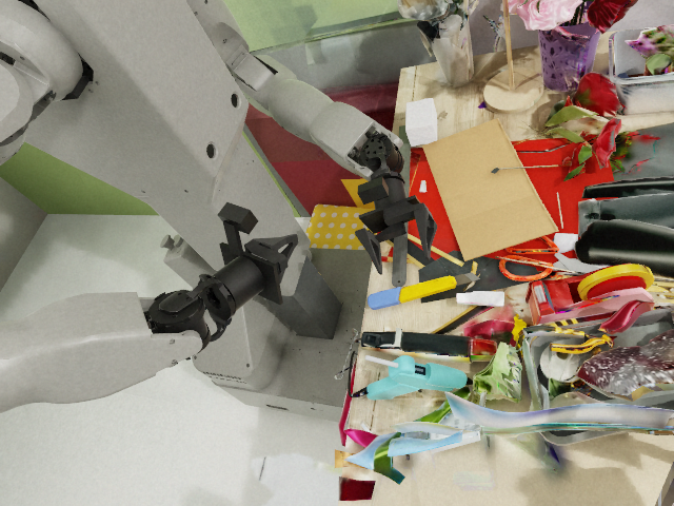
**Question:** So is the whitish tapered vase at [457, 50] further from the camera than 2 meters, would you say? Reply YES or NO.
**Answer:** NO.

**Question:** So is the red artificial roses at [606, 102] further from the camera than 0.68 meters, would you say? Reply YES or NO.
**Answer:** YES.

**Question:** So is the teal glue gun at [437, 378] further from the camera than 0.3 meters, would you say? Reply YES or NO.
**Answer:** YES.

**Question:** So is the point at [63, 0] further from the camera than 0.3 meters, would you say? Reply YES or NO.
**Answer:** YES.

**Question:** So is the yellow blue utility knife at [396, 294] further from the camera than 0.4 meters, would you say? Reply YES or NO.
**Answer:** YES.

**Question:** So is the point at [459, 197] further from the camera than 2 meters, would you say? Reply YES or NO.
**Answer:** NO.

